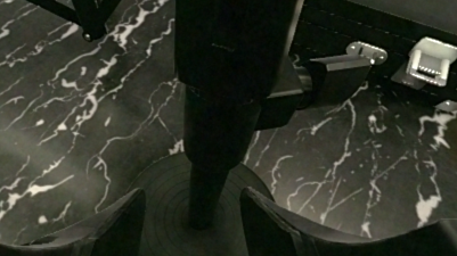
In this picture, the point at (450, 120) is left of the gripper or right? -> Right
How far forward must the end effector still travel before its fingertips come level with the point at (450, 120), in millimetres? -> 99 millimetres
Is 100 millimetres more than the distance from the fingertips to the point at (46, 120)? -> No
